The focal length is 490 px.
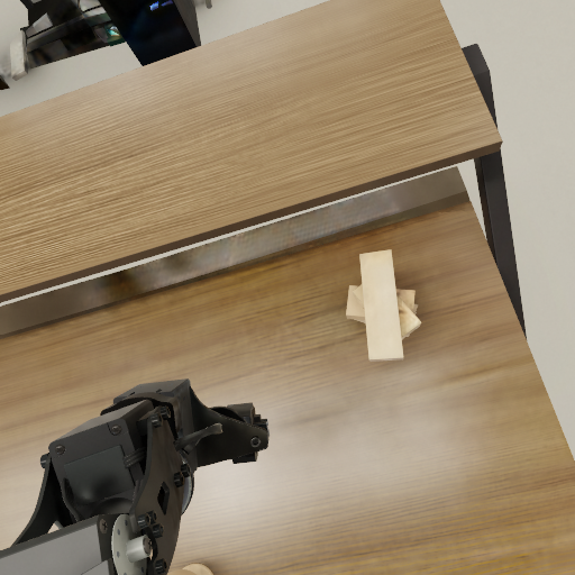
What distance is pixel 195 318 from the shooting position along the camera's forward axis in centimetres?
54.4

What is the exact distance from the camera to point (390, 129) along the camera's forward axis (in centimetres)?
41.4

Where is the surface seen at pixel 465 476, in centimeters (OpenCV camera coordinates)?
(16.3, 17.3, 44.5)

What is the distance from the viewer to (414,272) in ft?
1.672

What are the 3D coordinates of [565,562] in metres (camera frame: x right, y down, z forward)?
(0.235, 0.232, 0.412)

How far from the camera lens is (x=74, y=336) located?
0.568 metres

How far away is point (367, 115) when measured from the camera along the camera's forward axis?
0.422 meters

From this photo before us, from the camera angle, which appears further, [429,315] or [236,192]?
[429,315]

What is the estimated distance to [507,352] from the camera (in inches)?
18.47

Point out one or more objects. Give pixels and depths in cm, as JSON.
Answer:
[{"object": "rectangular block", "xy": [377, 309], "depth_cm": 41.6}]

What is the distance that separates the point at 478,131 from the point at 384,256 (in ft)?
0.414

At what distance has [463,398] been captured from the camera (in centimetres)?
46.5

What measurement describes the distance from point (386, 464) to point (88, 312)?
375 millimetres

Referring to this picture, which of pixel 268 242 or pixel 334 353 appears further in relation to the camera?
pixel 268 242

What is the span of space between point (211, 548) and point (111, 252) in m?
0.298

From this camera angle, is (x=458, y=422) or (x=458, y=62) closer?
(x=458, y=62)

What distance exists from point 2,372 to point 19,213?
0.708 feet

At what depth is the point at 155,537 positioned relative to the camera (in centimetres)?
15.0
